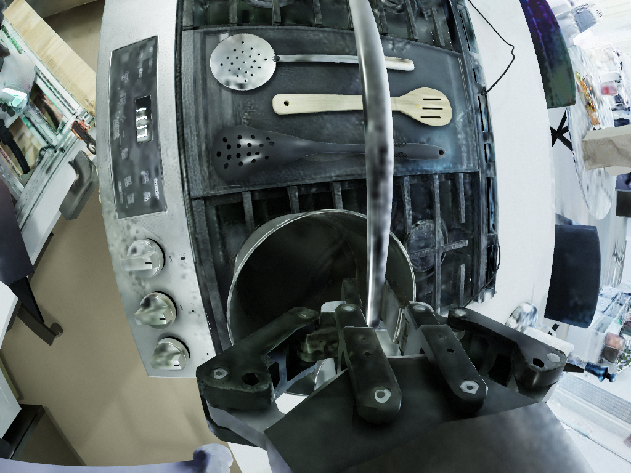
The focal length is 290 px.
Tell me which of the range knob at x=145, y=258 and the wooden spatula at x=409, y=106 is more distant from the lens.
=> wooden spatula
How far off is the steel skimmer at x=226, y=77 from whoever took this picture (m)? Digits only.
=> 0.322
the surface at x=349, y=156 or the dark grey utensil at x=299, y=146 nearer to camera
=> dark grey utensil at x=299, y=146
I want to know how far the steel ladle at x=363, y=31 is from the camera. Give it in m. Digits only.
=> 0.129
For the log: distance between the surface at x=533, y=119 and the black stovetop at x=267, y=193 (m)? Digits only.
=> 0.692
